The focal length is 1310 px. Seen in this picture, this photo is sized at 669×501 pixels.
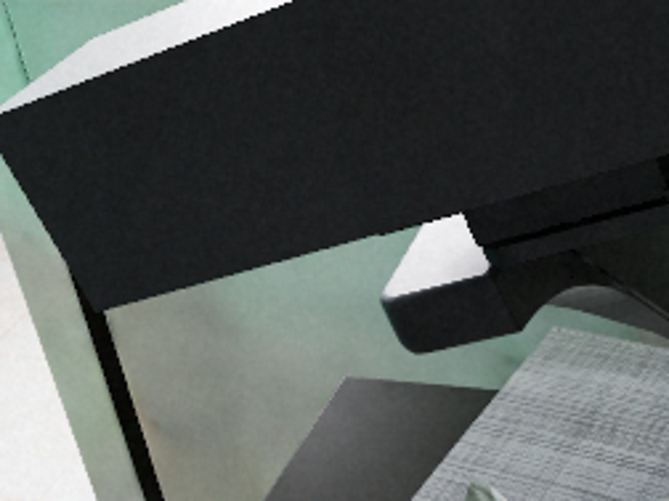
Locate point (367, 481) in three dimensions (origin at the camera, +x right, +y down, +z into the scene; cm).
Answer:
(1.3, 9.2, 52.1)

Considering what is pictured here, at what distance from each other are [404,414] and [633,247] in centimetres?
32.2

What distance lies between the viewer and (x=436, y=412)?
1.812 feet

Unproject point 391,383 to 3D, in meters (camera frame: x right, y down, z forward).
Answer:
(0.025, 0.059, 0.577)

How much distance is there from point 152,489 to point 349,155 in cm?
79.2

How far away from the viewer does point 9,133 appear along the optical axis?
14.4cm

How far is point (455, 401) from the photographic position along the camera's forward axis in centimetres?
55.6

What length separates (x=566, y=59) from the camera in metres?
0.118

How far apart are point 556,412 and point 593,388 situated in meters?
0.022

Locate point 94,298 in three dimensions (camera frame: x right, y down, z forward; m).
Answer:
(-0.027, 0.006, 0.151)

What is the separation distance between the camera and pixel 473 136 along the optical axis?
125 mm

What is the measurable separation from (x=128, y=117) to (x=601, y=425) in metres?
0.415

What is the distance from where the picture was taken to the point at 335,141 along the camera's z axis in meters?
0.130

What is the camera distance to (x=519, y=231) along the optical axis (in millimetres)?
184

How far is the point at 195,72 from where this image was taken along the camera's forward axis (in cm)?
13.2

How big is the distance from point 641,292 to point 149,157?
12.6 centimetres

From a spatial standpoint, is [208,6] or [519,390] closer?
[208,6]

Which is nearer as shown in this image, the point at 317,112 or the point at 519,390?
the point at 317,112

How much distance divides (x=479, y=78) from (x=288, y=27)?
1.9cm

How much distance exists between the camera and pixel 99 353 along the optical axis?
0.842m
